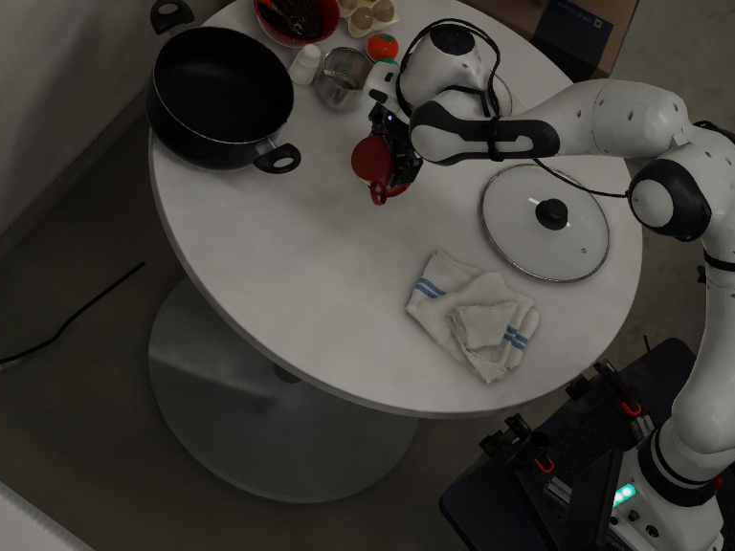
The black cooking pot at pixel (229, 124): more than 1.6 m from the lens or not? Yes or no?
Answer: Yes
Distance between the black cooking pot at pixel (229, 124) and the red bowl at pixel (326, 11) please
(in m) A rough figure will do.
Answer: About 0.3 m
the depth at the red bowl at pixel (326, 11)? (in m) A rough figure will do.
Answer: About 3.1 m
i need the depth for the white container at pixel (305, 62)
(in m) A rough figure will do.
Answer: About 3.0 m
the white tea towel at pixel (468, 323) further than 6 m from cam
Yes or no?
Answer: No
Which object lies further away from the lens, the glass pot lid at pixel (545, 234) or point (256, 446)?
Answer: Point (256, 446)
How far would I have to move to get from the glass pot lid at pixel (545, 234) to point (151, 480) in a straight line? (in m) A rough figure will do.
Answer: About 1.0 m
